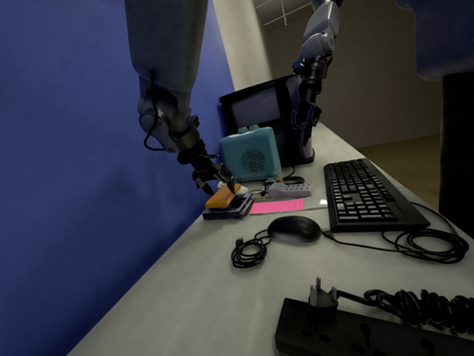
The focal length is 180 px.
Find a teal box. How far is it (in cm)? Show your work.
Pixel: (237, 151)
Edges: (243, 127), (254, 179)
Size in the image = sqrt((254 - 243)**2 + (179 - 127)**2) = 53 px
Real size ~ 22.4 cm
Distance from the camera = focal length * real size / size in the image = 180 * 22.4 / 53 = 76.1 cm
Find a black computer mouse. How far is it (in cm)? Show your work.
Pixel: (308, 232)
Edges: (269, 224), (321, 233)
Size in the image = sqrt((321 - 269)**2 + (233 - 224)**2) = 53 px
Real size ~ 10.8 cm
Distance from the camera = focal length * real size / size in the image = 180 * 10.8 / 53 = 36.7 cm
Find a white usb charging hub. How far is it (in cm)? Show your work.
Pixel: (300, 189)
Edges: (267, 190), (314, 189)
Size in the image = sqrt((314 - 267)**2 + (190 - 189)**2) = 47 px
Real size ~ 14.2 cm
Distance from the camera = focal length * real size / size in the image = 180 * 14.2 / 47 = 54.4 cm
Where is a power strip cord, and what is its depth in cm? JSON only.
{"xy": [411, 315], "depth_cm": 18.6}
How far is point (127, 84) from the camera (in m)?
0.454
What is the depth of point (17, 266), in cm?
25.0
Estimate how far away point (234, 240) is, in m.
0.442
